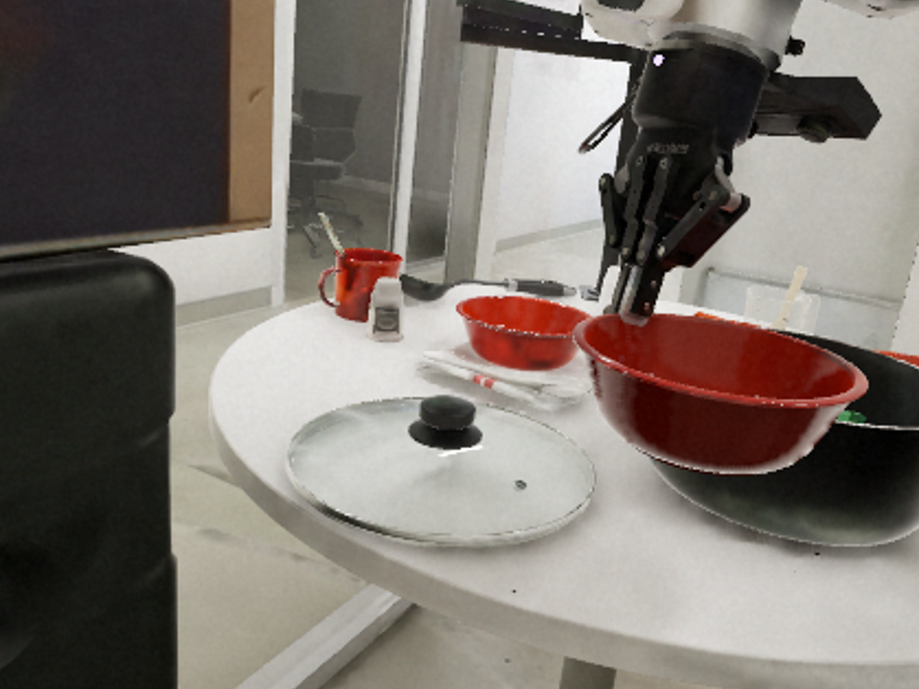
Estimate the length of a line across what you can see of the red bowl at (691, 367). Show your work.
Physical span ≈ 12.8 cm
Opposite edges: (588, 371), (834, 421)
Apparent span = √((834 - 588)² + (421 - 371)²) = 251 px
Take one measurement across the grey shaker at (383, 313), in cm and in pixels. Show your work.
Physical span ≈ 7.4 cm
Opposite edges: (383, 279), (383, 341)
Apparent span = 341 - 279 = 62 px
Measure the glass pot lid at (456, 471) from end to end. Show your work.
Physical span ≈ 24.1 cm
Opposite edges: (285, 471), (594, 471)
Apparent span = 594 - 285 = 309 px
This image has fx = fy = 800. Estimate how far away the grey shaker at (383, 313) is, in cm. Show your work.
Depth = focal length · physical span / apparent span = 800 · 7.4 / 62 = 95.5 cm
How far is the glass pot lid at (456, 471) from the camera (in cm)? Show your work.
Depth = focal length · physical span / apparent span = 800 · 24.1 / 309 = 62.4 cm
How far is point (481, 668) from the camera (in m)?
1.494
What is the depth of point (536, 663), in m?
1.523
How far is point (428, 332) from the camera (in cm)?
100.7
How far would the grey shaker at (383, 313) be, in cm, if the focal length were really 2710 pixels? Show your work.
Depth = focal length · physical span / apparent span = 2710 · 7.4 / 62 = 323.5 cm
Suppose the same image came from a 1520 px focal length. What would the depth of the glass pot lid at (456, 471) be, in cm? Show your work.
Depth = focal length · physical span / apparent span = 1520 · 24.1 / 309 = 118.6 cm
